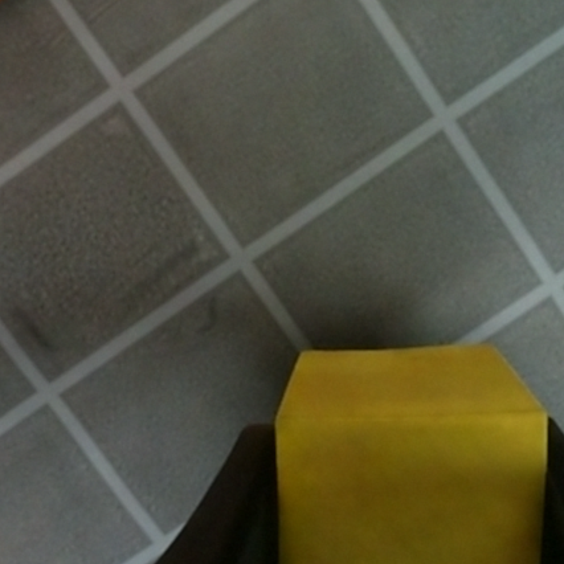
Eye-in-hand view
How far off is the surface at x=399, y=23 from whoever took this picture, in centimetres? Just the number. 12.1
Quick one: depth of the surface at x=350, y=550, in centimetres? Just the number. 8.4
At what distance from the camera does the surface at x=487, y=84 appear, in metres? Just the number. 0.120
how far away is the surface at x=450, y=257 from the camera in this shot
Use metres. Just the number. 0.125
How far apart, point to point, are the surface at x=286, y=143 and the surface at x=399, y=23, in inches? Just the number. 1.2
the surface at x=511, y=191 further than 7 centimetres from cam yes
